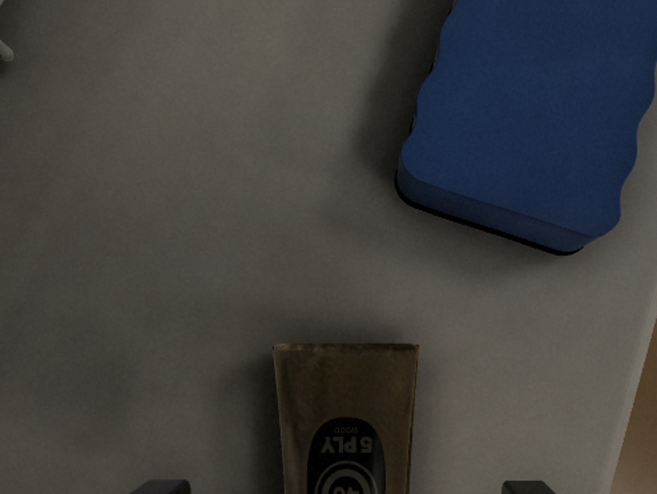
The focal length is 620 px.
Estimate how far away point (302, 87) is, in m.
0.165
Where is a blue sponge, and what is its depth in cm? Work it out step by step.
Position in the image: (511, 97)
Endpoints: (435, 56), (643, 115)
Apparent size = √((643 - 435)² + (115 - 56)²) = 216 px
Physical size ≈ 5.0 cm
Distance = focal length · physical size / apparent size = 620 · 5.0 / 216 = 14.4 cm
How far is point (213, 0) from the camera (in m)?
0.168
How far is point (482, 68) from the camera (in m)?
0.144
